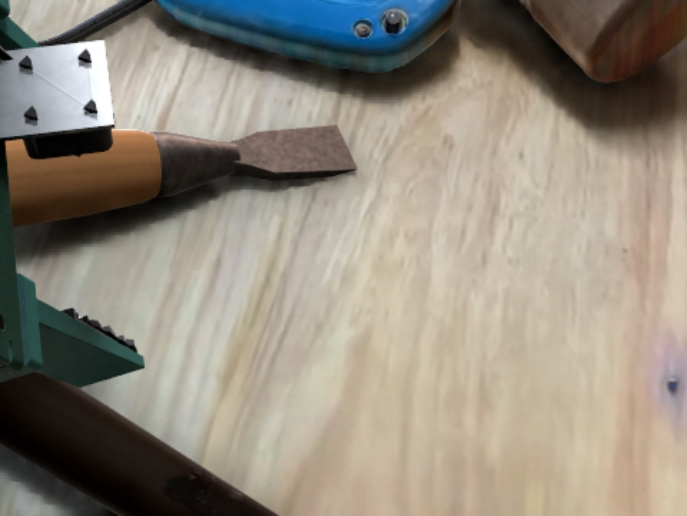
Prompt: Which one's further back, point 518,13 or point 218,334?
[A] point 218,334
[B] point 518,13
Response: B

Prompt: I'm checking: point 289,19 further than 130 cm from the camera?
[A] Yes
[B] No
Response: B

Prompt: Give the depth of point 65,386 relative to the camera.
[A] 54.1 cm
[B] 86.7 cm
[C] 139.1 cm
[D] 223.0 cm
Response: A

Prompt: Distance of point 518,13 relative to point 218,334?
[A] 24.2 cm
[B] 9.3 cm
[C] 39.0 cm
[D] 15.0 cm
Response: A

